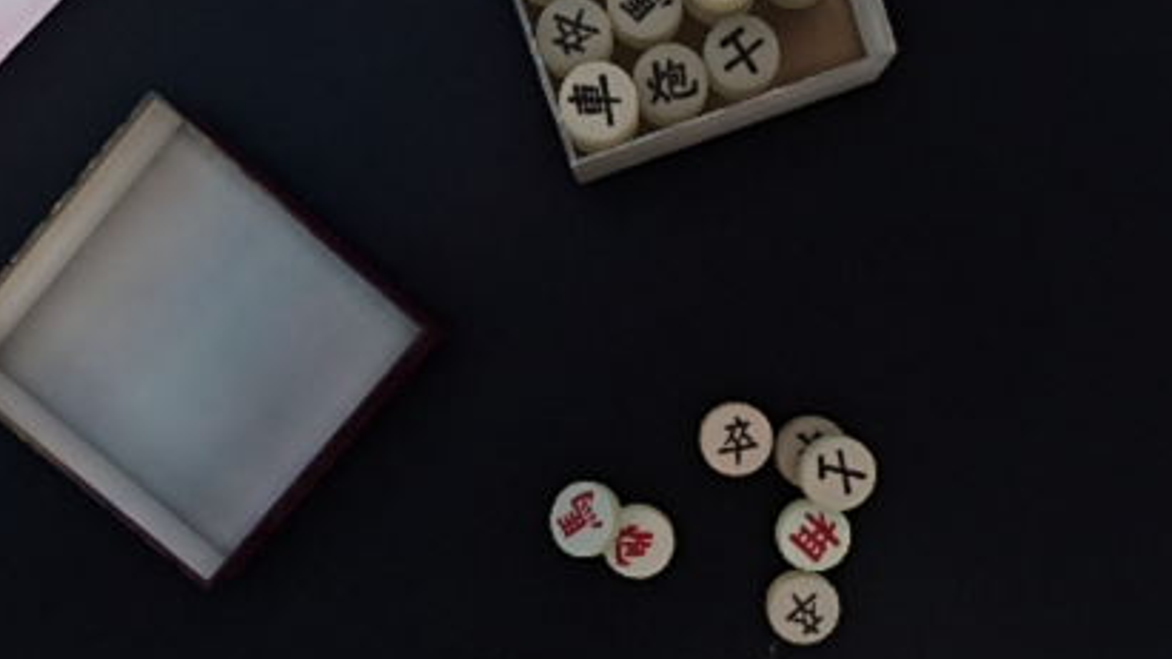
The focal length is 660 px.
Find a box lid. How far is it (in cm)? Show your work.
Position in the image: (206, 338)
Endpoints: (42, 221), (333, 463)
Size in the image = sqrt((333 - 42)**2 + (463 - 221)**2) = 378 px
Real size ~ 12.9 cm
Distance = focal length * real size / size in the image = 660 * 12.9 / 378 = 22.5 cm
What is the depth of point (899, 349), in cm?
25.0
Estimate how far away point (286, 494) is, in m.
0.232
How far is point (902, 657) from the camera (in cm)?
25.8
